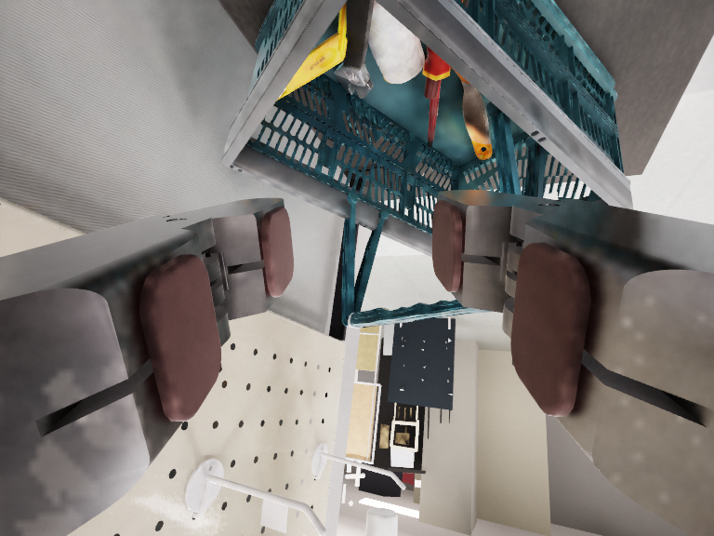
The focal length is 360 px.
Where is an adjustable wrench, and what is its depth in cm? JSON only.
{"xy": [355, 76], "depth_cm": 34.8}
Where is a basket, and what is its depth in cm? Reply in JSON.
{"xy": [537, 73], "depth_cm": 25.6}
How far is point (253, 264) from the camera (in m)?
0.120
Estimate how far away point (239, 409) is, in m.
0.293
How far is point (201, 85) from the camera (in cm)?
30.9
